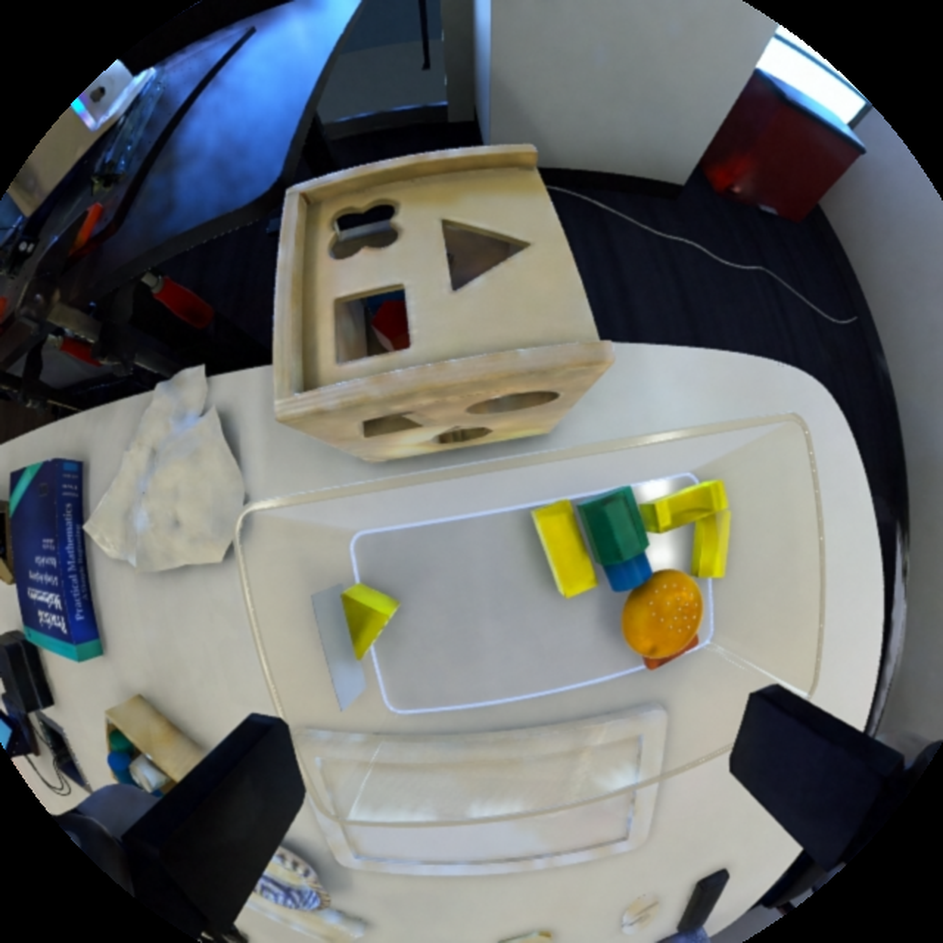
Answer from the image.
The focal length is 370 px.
camera view, up or down, to get the fingers pointed at the white wipe at (153, 486)
Answer:
up
What lateral and vertical jog brings the TCP onto the line toward the point at (224, 152)? Answer in millimetres. Count right and down as positive.
Answer:
[-178, -274]
Are my fingertips within 600 mm of the small box at (167, 753)?
Answer:
yes
How big is the gap between the gripper tips and the wooden shape sorter box at (488, 310)? Answer in millimetres.
Answer:
150
